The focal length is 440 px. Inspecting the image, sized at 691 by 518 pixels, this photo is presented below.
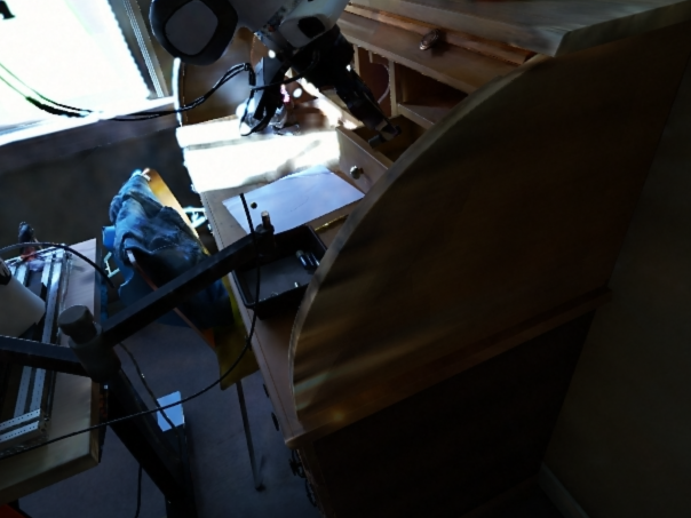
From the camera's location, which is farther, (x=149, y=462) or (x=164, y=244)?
(x=149, y=462)

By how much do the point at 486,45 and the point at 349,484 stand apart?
0.683 meters

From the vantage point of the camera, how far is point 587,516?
1055 millimetres

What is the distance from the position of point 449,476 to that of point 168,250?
744mm

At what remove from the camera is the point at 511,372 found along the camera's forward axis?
75.1cm

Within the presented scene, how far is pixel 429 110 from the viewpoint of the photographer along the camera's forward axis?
71.5 cm

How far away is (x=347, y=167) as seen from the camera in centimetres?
75.3

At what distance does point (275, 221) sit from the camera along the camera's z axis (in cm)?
96.2

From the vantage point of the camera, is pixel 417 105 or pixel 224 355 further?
pixel 224 355

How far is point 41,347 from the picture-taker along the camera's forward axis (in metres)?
0.445

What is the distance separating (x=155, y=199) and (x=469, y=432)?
907 millimetres

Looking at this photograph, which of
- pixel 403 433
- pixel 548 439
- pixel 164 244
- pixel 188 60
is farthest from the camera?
pixel 548 439

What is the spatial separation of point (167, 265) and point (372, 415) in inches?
21.44

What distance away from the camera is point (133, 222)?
0.974 meters

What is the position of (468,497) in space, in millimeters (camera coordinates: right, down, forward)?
(285, 556, 1019)

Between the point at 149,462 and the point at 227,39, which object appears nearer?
the point at 227,39

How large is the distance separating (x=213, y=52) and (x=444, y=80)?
0.274m

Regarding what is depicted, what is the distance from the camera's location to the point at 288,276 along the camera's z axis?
0.812 metres

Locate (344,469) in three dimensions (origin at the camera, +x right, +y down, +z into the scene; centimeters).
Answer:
(-0.1, 33.9, 70.3)

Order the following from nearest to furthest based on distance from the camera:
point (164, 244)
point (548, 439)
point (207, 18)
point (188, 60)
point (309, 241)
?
1. point (207, 18)
2. point (188, 60)
3. point (309, 241)
4. point (164, 244)
5. point (548, 439)

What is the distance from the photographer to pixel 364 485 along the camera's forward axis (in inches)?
30.07

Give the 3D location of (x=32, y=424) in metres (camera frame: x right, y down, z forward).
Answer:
(-0.452, 0.239, 0.624)

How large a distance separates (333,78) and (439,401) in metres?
0.513
